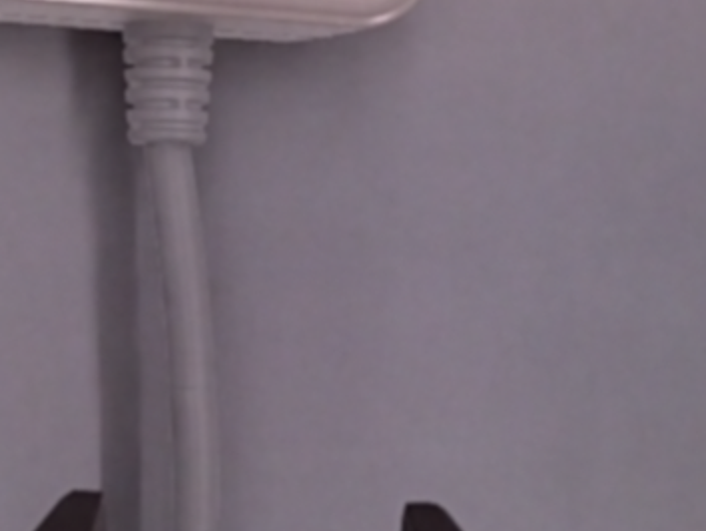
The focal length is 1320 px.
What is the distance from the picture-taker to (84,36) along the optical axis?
18.8 centimetres

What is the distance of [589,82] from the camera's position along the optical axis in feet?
0.765

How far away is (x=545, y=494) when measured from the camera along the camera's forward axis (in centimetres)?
23.1

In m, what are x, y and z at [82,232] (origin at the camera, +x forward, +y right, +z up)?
(0.189, -0.039, 0.005)

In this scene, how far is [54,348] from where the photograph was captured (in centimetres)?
18.8

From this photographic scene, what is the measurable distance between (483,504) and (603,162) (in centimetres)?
6.2

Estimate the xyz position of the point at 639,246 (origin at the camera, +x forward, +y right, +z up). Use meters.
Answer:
(0.239, 0.050, 0.004)

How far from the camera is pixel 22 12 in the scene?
0.168 m

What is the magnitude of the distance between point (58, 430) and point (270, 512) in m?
0.037

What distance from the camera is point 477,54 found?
0.222 meters

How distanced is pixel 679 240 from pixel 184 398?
0.106 meters

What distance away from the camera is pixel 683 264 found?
24.4cm

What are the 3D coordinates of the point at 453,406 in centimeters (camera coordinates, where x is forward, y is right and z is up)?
(22.2, 1.6, -2.3)

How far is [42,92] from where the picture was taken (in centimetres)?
18.5

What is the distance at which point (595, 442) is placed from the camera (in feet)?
0.774
